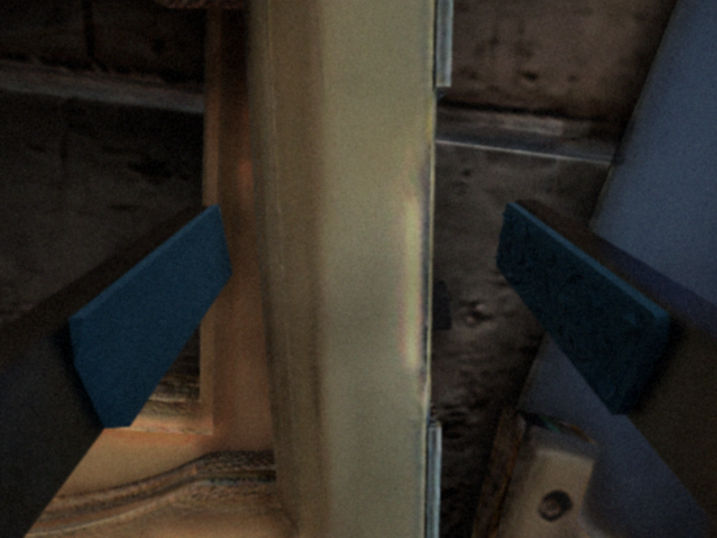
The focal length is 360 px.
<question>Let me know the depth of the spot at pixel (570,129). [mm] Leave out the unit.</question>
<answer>141</answer>
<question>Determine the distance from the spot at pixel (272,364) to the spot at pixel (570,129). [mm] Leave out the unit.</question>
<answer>138</answer>
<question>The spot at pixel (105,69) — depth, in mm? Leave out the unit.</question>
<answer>138</answer>
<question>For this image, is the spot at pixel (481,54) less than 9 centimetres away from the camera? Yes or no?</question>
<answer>No</answer>
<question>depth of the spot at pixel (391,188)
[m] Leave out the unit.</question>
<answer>0.087</answer>
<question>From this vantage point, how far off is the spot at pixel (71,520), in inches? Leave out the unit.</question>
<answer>4.9</answer>
